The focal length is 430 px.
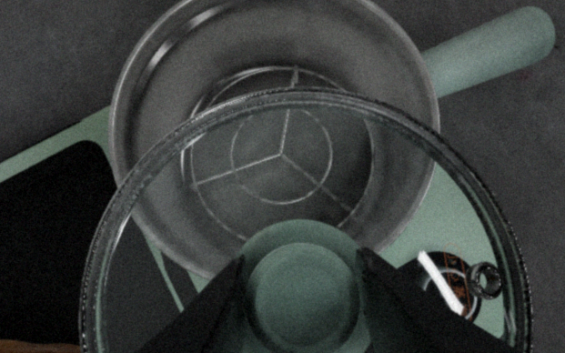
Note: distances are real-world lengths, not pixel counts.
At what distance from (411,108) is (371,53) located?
0.041 metres

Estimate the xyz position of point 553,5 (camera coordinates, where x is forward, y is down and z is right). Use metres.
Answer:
(0.358, -0.144, 0.228)

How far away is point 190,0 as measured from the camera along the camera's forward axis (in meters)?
0.215

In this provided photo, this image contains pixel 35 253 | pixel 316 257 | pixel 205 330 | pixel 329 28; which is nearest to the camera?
pixel 205 330

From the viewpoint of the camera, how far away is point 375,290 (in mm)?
106

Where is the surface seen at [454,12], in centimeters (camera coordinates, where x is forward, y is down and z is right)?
(36.1, -13.9, 14.5)

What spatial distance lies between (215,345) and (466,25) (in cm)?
35.8

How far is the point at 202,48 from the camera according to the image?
0.822ft

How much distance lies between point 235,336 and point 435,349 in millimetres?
47

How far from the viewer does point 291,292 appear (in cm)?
11.0

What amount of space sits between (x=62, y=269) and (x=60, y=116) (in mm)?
138

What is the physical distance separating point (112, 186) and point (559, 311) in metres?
0.336

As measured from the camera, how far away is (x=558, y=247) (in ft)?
1.062

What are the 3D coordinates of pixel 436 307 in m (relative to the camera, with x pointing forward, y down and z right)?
(0.091, 0.028, 0.033)

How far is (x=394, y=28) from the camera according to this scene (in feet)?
0.685

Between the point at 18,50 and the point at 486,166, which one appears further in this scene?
the point at 18,50

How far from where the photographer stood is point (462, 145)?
34.0cm

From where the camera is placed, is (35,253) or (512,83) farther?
(512,83)

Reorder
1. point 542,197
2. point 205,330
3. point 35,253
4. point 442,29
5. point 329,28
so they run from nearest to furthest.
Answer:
1. point 205,330
2. point 329,28
3. point 35,253
4. point 542,197
5. point 442,29

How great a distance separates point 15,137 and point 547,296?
43.8 centimetres

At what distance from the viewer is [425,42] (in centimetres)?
35.7

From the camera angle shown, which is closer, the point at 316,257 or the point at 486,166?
the point at 316,257

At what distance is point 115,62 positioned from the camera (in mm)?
366
